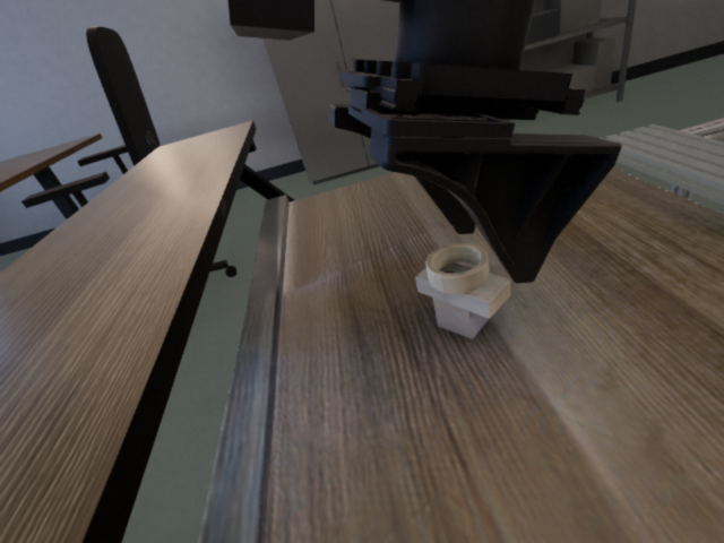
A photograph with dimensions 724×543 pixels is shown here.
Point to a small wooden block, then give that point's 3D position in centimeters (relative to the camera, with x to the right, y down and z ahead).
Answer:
(459,320), at (7.2, 3.6, 27.7)

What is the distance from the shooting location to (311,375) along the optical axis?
289 millimetres

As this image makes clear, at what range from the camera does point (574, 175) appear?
0.173 m

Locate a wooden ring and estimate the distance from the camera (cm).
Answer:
[451, 281], 24.9 cm

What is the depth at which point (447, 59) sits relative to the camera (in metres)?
0.152

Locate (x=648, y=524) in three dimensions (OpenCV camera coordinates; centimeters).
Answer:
(12.8, 11.3, 16.9)

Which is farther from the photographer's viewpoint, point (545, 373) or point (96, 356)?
point (545, 373)

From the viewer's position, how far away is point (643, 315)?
0.863ft

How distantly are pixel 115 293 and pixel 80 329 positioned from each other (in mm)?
26

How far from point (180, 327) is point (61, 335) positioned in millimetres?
56

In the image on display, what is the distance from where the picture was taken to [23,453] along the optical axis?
0.372 feet

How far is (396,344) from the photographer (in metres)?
0.295

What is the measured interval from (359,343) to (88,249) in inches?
7.86

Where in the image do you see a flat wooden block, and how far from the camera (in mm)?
[482, 306], 247 mm

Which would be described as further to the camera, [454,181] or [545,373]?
[545,373]

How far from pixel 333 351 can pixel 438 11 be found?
234mm

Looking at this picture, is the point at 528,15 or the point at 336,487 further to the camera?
the point at 336,487

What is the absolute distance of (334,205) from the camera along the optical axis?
1.807 feet

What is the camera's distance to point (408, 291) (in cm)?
34.5

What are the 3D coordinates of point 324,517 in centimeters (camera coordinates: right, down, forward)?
(-2.0, 13.2, 20.3)
